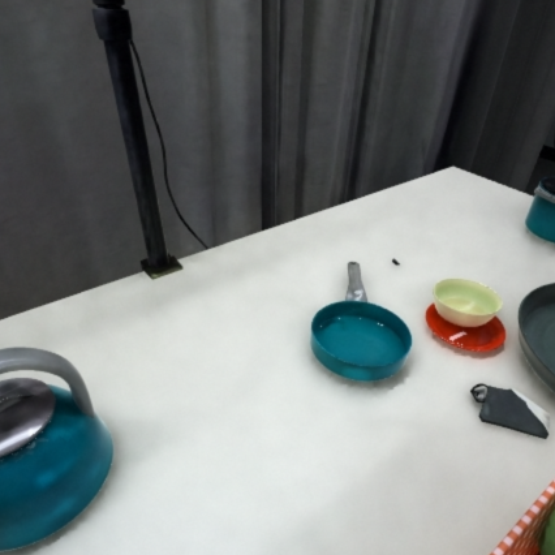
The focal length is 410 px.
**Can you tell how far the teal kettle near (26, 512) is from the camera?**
28.9 cm

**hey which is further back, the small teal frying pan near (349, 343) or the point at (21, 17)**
The point at (21, 17)

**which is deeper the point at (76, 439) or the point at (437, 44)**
The point at (437, 44)

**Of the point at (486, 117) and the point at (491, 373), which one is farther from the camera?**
The point at (486, 117)

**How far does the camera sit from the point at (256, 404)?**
41.1 cm

